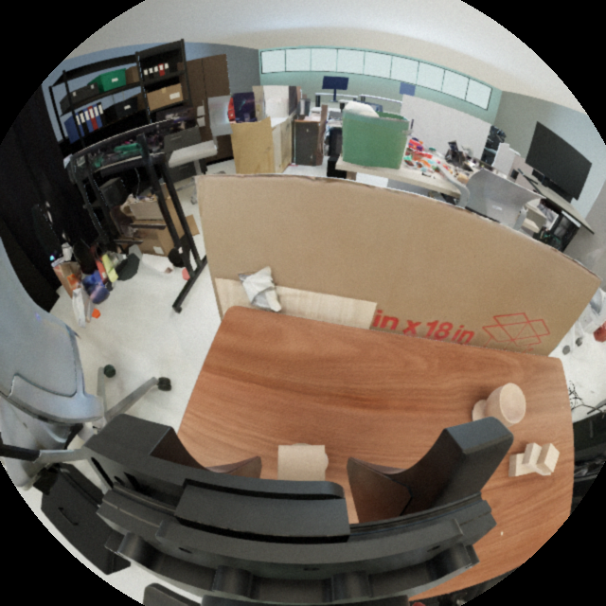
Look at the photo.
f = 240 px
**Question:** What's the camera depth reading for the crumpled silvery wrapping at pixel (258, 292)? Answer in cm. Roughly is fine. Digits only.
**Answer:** 30

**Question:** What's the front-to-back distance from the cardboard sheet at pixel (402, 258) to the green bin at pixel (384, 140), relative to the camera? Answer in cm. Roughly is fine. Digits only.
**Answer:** 69

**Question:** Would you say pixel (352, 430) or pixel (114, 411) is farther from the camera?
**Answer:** pixel (114, 411)

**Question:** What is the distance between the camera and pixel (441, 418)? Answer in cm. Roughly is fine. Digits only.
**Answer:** 21

